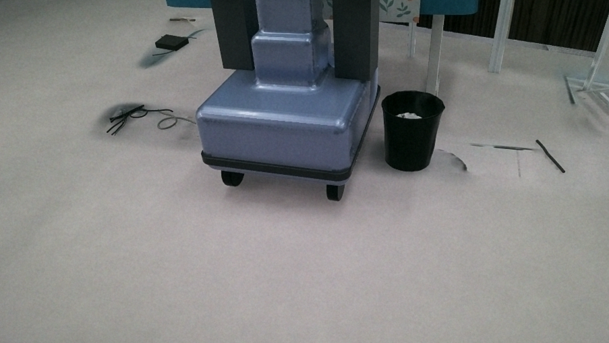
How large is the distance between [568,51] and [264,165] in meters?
1.780

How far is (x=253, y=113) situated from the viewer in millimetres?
1576

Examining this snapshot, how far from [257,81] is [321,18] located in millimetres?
340

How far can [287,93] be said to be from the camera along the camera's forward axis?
1.673 meters

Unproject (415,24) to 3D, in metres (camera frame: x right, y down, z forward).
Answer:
(0.687, -0.907, 2.734)

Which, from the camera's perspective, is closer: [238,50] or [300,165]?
[300,165]

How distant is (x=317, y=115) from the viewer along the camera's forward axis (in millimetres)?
1521

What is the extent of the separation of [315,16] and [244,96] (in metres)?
0.391

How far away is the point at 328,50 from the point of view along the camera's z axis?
1803mm

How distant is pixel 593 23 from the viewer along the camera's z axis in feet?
7.180

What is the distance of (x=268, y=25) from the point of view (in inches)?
64.08

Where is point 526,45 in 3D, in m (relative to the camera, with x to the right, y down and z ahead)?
(1.216, -0.691, 2.422)

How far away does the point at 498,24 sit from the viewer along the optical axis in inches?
96.15

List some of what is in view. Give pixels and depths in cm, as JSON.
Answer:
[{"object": "waste bin", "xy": [411, 140], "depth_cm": 178.8}, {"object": "flat black box", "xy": [168, 41], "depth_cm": 331.3}]

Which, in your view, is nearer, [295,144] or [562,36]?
[295,144]

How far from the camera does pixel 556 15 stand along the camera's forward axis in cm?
226.6

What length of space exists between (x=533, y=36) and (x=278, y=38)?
1.556 metres

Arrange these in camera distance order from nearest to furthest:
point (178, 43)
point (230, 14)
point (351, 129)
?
point (351, 129) < point (230, 14) < point (178, 43)
